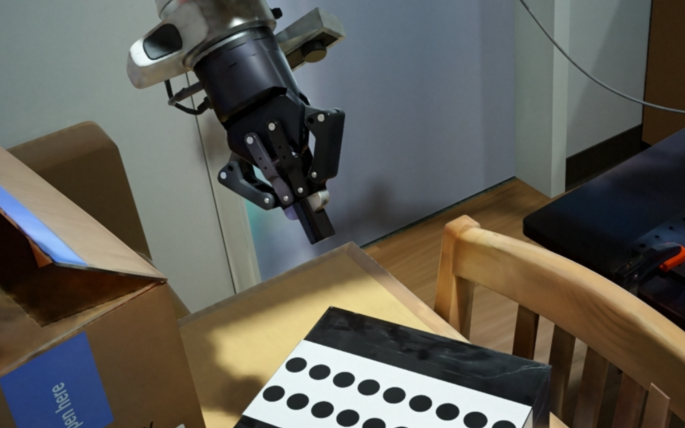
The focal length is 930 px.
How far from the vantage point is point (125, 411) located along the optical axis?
0.768m

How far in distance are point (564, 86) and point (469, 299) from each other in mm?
1454

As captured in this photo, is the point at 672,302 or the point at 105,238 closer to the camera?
the point at 105,238

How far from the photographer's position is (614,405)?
1950 mm

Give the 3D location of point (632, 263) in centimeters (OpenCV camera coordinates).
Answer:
(31.9, 5.4, 102.4)

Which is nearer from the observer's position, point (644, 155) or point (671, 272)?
point (671, 272)

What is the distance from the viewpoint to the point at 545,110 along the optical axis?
8.072 feet

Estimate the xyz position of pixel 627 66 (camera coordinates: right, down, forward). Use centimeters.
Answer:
(77.3, -40.1, 253.1)

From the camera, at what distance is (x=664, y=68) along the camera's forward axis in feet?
8.146

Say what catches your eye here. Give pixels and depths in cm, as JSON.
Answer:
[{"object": "wooden chair", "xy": [649, 333], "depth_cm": 87.1}]

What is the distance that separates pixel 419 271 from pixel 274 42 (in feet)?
5.442

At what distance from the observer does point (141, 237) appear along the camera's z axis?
1791 millimetres

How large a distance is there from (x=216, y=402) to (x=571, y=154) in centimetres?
178.7

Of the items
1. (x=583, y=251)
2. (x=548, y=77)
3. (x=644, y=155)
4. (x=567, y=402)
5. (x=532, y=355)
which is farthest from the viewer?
(x=548, y=77)

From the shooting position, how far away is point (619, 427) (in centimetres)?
94.9

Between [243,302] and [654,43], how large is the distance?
174.2cm

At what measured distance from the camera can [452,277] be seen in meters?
1.064

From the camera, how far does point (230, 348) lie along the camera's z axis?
3.497ft
